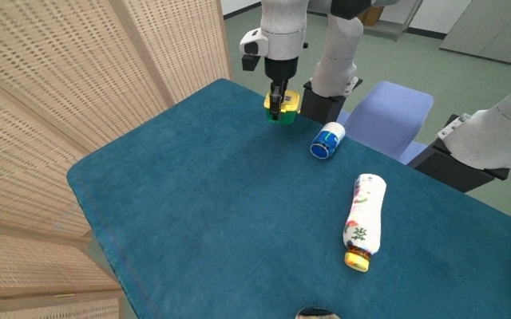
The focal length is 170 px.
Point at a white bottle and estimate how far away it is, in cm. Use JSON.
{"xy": [367, 203], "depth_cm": 38.8}
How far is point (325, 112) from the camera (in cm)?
75.0
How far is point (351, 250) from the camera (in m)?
0.349
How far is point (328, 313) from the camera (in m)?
0.288
